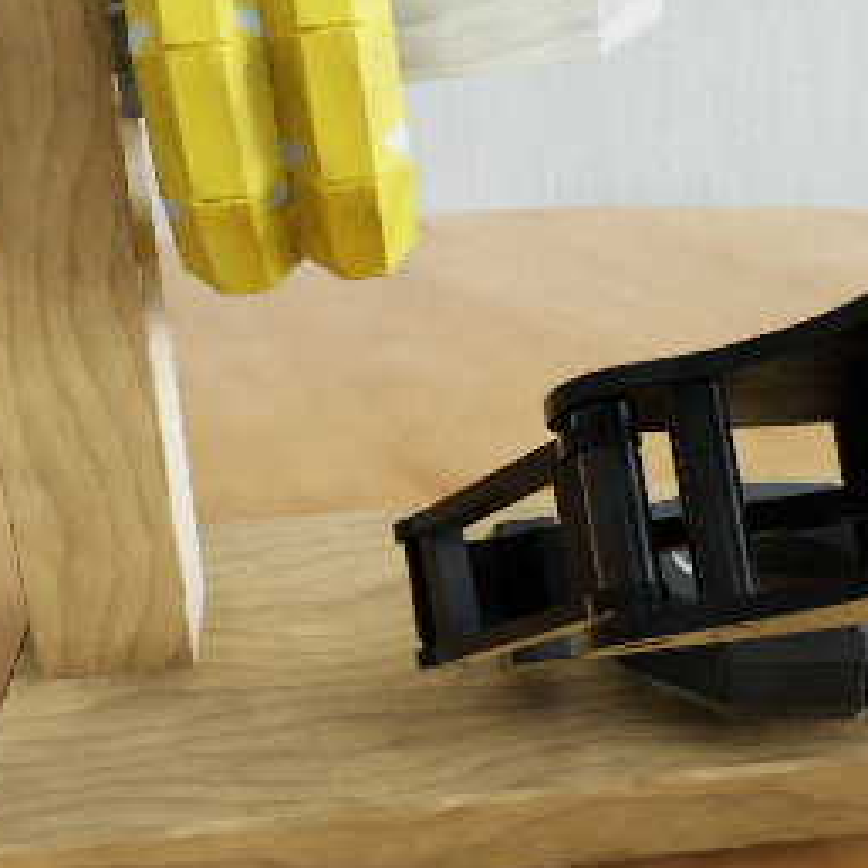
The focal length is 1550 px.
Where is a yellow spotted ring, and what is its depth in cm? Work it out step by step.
Position in the image: (322, 72)
Endpoints: (274, 95), (397, 78)
Span in the image = sqrt((397 - 274)**2 + (95 - 78)**2) = 124 px
Actual span ~ 1.4 cm
Distance = focal length * actual span / span in the image = 1550 * 1.4 / 124 = 17.5 cm
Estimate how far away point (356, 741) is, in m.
0.20
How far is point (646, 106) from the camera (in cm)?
57.7
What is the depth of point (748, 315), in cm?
42.2
